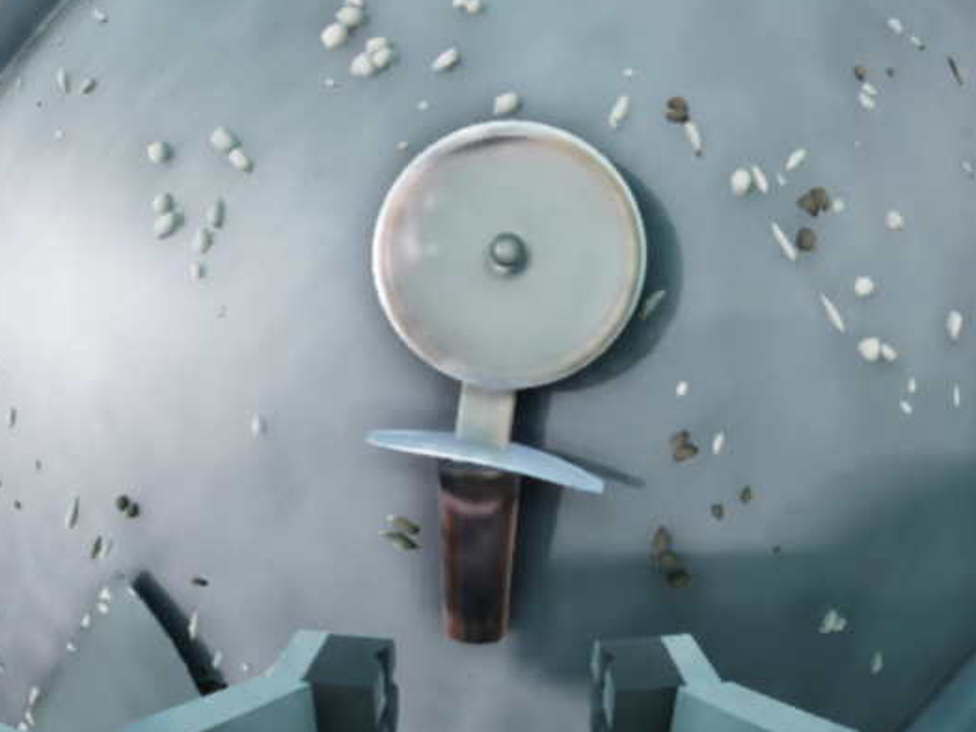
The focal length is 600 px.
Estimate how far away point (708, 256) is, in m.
0.143
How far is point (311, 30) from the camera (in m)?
0.137
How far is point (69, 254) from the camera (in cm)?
14.0
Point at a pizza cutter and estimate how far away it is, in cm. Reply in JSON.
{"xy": [505, 300], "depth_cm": 13.2}
